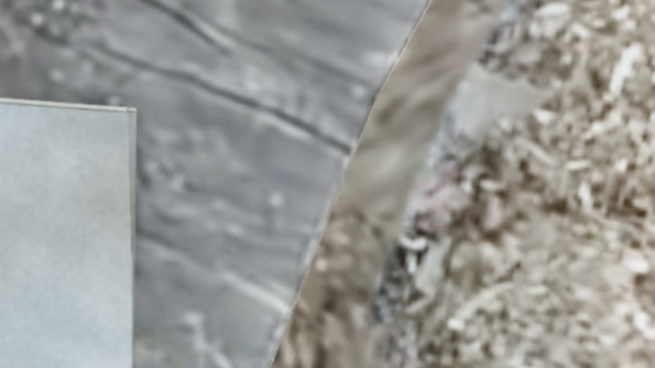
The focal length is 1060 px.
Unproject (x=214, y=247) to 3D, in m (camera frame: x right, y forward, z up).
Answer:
(-0.022, 0.200, -0.012)

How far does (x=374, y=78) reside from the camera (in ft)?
0.65

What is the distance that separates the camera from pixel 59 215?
19.8 centimetres

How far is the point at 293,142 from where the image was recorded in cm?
19.9

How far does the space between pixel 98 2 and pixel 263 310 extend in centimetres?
6.6

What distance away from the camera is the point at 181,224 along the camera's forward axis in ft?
0.66

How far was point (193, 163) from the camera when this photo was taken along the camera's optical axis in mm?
199

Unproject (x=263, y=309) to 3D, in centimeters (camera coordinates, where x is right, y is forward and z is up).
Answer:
(-1.2, 20.0, -2.4)

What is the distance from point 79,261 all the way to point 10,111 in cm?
3.1

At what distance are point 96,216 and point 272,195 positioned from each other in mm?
34

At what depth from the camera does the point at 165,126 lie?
19.9 cm

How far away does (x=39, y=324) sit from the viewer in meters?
0.20

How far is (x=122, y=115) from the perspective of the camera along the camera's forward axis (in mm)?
197

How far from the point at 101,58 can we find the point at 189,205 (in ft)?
0.10

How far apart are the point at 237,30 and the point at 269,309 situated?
0.05 meters

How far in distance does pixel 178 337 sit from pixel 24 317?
0.097 ft

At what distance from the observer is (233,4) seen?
19.9cm

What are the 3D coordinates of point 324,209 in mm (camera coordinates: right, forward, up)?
(-1, 199, -5)
